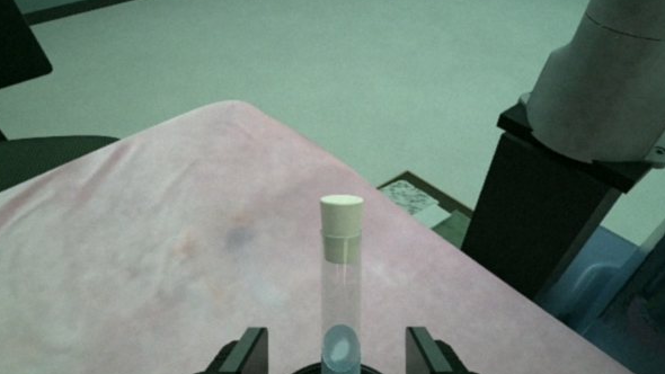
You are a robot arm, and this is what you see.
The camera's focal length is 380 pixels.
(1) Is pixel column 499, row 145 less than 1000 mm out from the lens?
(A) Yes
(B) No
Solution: (A)
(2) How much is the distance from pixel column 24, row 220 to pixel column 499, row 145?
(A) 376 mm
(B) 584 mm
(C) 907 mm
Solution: (B)
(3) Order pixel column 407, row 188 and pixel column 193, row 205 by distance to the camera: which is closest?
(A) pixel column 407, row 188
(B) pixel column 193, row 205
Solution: (B)
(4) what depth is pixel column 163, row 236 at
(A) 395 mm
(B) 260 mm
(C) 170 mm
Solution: (A)
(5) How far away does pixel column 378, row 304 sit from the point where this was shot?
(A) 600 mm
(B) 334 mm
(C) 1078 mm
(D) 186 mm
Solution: (B)
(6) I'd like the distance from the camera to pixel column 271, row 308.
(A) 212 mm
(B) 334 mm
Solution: (B)
